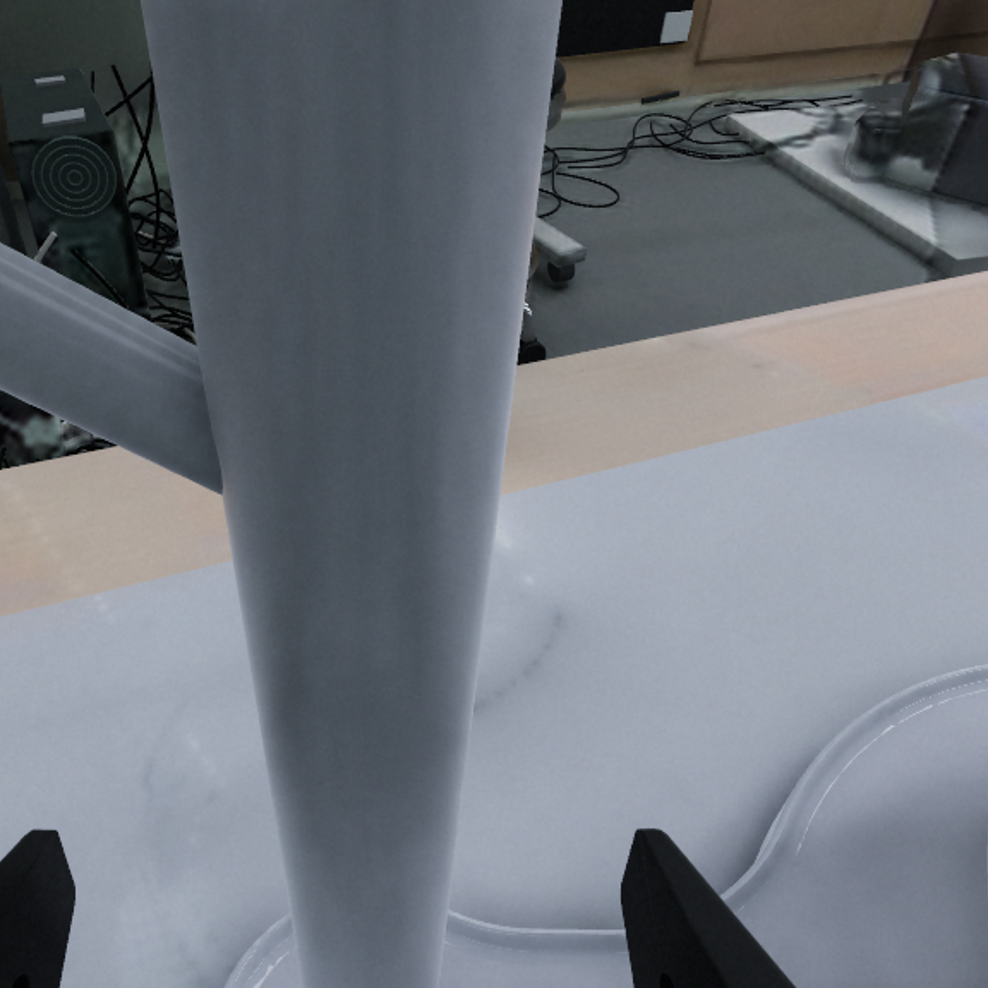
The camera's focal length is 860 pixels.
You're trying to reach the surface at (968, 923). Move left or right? right
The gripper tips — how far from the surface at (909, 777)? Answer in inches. 5.2
